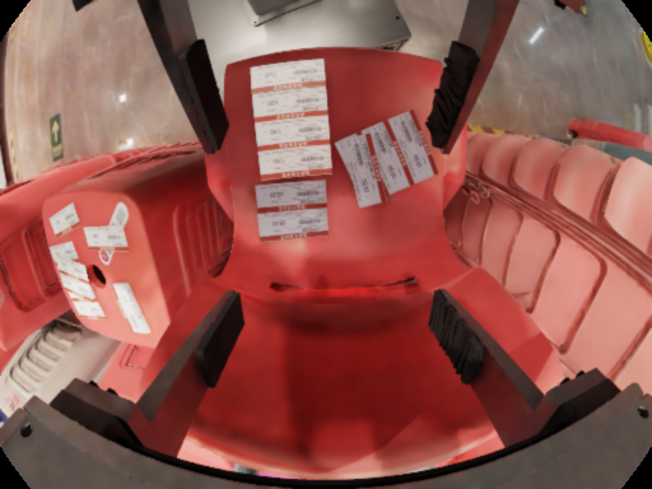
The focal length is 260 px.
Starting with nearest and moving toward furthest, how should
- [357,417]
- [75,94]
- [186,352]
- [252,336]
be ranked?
[186,352] → [357,417] → [252,336] → [75,94]

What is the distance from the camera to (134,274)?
1.010 feet

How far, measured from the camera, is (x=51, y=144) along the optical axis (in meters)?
0.896

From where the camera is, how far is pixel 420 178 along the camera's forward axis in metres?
0.332

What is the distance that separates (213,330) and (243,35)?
2.266 feet

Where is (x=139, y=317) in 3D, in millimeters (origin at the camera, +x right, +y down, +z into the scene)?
(-295, 116, 335)

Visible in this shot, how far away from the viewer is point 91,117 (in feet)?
2.873

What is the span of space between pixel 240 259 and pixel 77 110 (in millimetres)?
1549

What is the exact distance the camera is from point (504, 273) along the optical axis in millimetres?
322

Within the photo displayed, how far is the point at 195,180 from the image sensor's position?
0.401m

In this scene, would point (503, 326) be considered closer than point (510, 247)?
Yes

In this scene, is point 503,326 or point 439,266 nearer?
point 503,326

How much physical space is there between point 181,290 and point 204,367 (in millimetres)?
348

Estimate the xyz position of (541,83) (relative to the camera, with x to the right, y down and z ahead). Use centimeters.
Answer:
(107.3, -80.0, 82.3)

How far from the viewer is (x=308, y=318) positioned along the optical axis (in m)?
0.287

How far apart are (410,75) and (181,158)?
1.361ft

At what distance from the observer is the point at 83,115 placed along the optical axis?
86.3 centimetres
